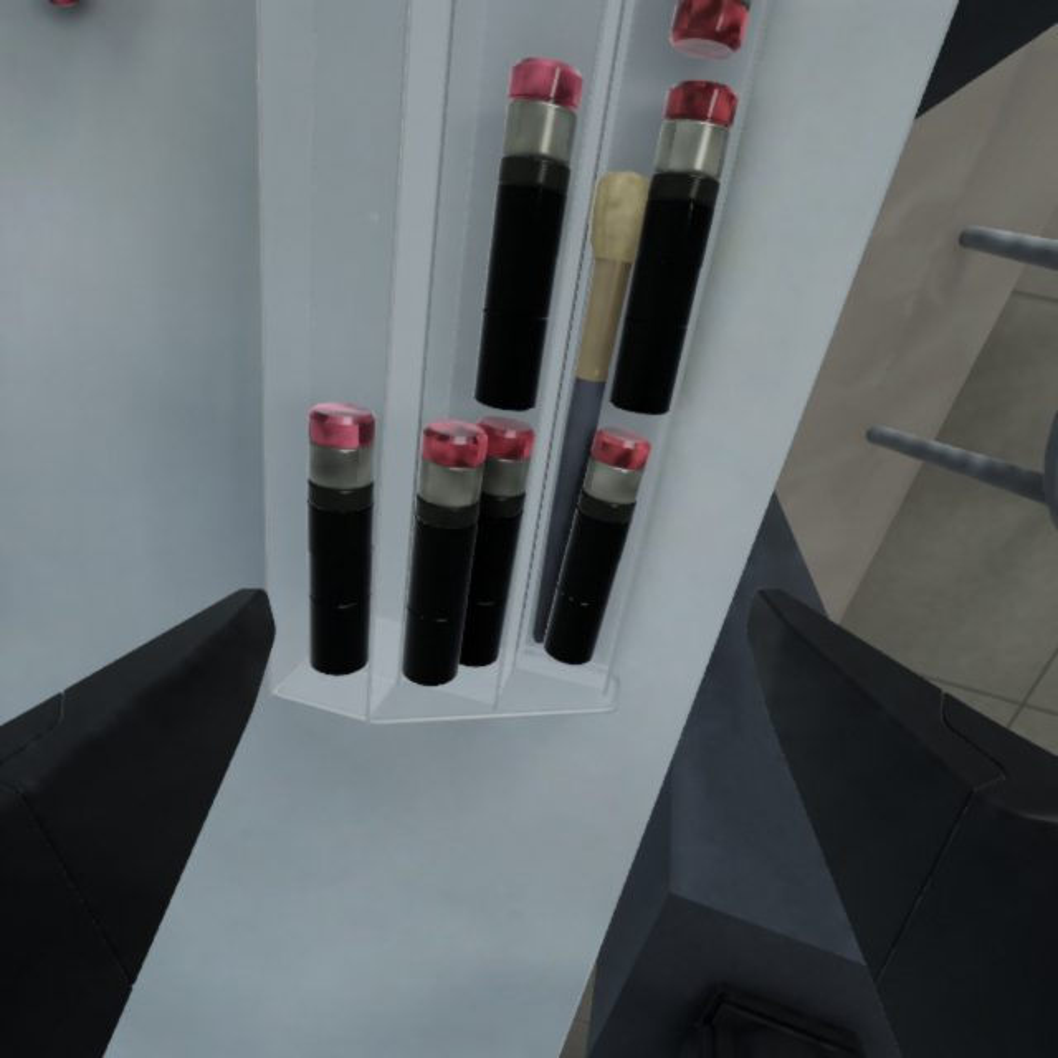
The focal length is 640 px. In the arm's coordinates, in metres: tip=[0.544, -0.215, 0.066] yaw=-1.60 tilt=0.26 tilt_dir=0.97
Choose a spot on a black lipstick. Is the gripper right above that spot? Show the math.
Black lipstick: pixel (508, 361)
Going straight down, the gripper lands at: (586, 465)
Error right in the picture ~ -0.018 m
Error up in the picture ~ 0.035 m
Picture right, in the arm's axes = (cos(yaw), sin(yaw)) = (cos(-1.60), sin(-1.60)) = (-0.029, -1.000)
Picture up, in the arm's axes = (-sin(yaw), cos(yaw)) = (1.000, -0.029)
Move = error right * picture right + error up * picture up = -0.018 * (-0.029, -1.000) + 0.035 * (1.000, -0.029) = (0.036, 0.017) m
New position = tip + move = (0.544, -0.215) + (0.036, 0.017) = (0.580, -0.198) m
Length of the move = sqrt(0.036**2 + 0.017**2) = 0.040 m
Lined up (within 0.02 m)? 0.040 >= 0.02, so no
